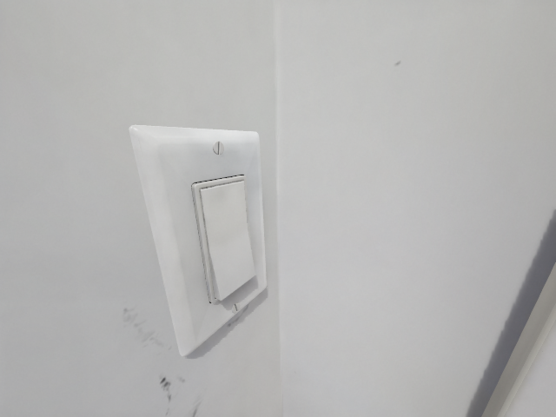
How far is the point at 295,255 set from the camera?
0.530 ft

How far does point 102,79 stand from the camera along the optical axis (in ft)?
0.211

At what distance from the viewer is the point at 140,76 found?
2.84 inches

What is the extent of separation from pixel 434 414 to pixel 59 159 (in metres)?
0.235

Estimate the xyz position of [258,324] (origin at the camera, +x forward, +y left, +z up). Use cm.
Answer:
(16.6, 1.6, -9.7)

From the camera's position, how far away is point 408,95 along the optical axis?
9.4 centimetres

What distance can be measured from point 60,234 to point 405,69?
0.151 m

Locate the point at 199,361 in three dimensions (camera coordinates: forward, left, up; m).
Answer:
(0.120, 0.048, -0.093)

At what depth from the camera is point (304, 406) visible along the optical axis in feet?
0.690

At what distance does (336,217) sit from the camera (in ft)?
0.434

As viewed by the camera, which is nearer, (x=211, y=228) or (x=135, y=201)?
(x=135, y=201)

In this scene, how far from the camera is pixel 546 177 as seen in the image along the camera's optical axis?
0.253 ft

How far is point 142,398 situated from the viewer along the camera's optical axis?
0.309 ft

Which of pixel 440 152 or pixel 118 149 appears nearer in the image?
pixel 118 149

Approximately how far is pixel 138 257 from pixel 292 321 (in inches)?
5.96

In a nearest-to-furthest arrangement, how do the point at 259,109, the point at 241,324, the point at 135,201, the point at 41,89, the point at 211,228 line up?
the point at 41,89
the point at 135,201
the point at 211,228
the point at 259,109
the point at 241,324

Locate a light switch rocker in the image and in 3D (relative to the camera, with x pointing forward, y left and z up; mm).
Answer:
(223, 248), at (108, 30, -22)

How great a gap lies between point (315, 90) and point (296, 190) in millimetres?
64
